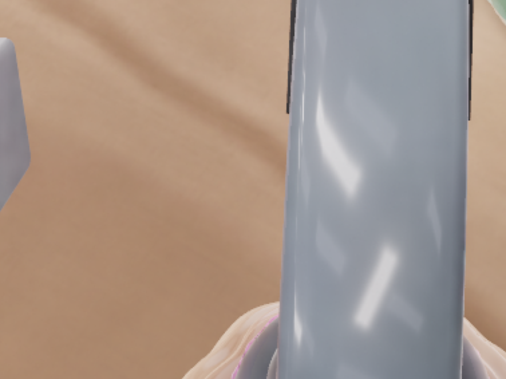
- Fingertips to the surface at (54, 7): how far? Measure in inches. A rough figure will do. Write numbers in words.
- ten inches
